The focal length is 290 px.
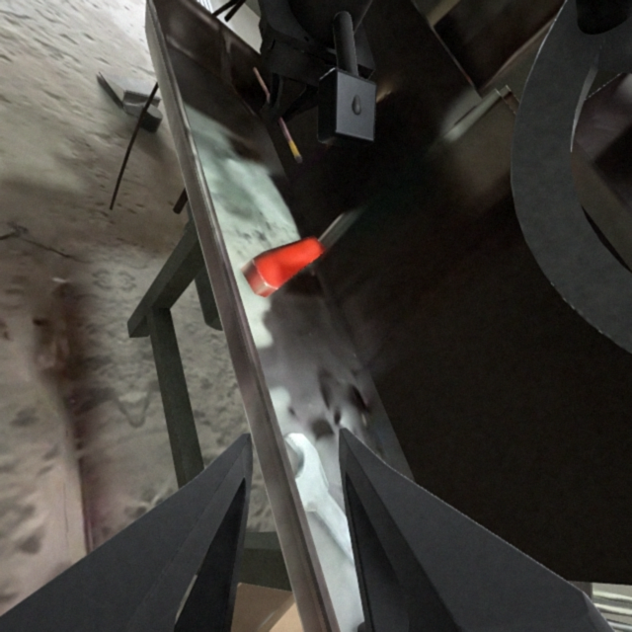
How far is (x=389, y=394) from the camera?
28.0 centimetres

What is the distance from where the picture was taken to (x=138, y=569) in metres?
0.04

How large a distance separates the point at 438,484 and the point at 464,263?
190mm

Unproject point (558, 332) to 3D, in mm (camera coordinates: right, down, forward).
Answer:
(166, 11, 197)

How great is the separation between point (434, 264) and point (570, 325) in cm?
10.2

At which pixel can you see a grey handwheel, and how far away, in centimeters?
(537, 206), 7.9 centimeters

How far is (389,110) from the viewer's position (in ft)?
0.92

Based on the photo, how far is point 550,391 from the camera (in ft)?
0.66

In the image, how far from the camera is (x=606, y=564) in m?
0.18

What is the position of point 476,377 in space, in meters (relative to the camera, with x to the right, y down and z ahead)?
(0.128, 0.049, 0.230)

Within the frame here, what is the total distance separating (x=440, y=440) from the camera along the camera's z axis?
0.815ft

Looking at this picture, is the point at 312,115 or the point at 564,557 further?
the point at 312,115

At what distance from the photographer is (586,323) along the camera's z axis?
0.617ft

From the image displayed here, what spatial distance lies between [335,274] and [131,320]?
621 mm

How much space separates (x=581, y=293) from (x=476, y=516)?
23.7 centimetres

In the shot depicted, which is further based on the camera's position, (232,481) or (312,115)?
(312,115)

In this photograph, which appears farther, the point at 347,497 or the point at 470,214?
the point at 470,214

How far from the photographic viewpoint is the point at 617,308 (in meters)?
0.07
